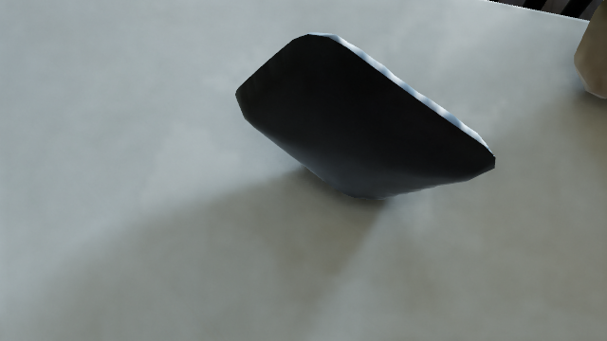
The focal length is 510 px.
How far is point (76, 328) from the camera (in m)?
0.26
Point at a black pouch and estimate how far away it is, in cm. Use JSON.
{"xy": [397, 133], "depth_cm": 20.5}
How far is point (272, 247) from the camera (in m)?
0.28
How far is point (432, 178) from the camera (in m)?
0.23
